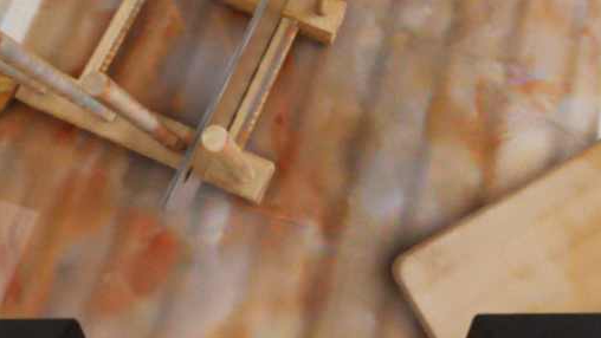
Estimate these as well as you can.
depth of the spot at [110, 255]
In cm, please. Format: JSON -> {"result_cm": 22.8}
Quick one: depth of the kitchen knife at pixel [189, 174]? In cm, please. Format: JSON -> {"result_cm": 15.8}
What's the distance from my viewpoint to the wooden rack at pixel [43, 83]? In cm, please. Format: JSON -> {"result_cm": 16.8}
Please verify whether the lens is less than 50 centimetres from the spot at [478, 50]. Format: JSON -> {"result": true}
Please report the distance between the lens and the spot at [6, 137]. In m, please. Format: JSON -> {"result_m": 0.241}
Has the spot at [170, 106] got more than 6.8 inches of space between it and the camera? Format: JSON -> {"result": true}
